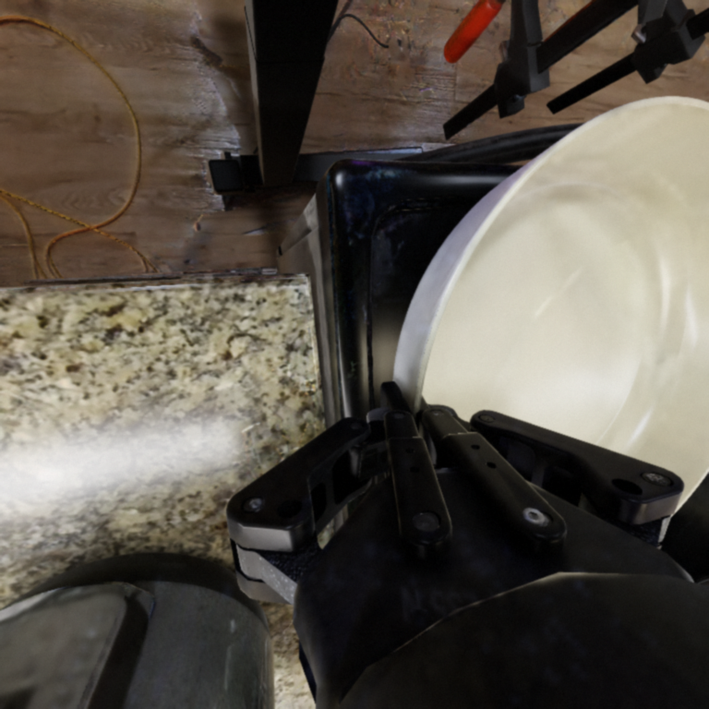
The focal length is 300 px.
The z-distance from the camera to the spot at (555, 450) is 0.100 m.
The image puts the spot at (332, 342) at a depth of 0.210 m.
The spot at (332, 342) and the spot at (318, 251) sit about 0.068 m from each other.
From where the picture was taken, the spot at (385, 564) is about 0.066 m away.
